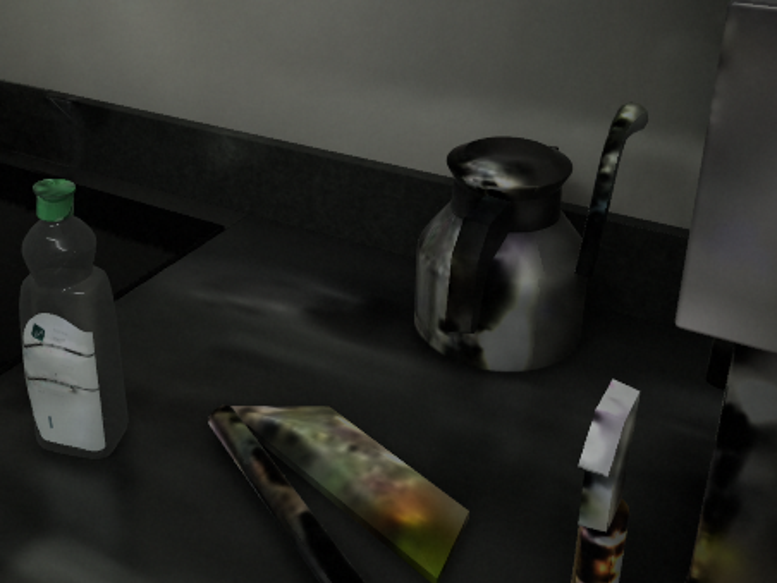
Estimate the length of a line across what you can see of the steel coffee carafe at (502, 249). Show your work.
Real span: about 21.7 cm
Opposite edges: (497, 371), (507, 135)
Span in pixels = sqrt((507 - 497)^2 + (371 - 135)^2) = 236 px
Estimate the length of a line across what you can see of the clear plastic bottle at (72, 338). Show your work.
Real span: about 7.3 cm
Opposite edges: (22, 344), (118, 333)
Span in pixels = sqrt((118 - 22)^2 + (344 - 333)^2) = 97 px
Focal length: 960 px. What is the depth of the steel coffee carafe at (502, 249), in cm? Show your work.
Depth = focal length * real span / span in pixels = 960 * 21.7 / 236 = 88.3 cm
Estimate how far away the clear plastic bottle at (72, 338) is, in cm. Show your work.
Depth = focal length * real span / span in pixels = 960 * 7.3 / 97 = 72.2 cm
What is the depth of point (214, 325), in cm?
95.5
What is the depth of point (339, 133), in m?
1.103
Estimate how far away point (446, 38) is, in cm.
99.1
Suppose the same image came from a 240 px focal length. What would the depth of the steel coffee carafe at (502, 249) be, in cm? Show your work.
Depth = focal length * real span / span in pixels = 240 * 21.7 / 236 = 22.1 cm
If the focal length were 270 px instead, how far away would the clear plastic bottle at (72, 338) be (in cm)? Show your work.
Depth = focal length * real span / span in pixels = 270 * 7.3 / 97 = 20.3 cm
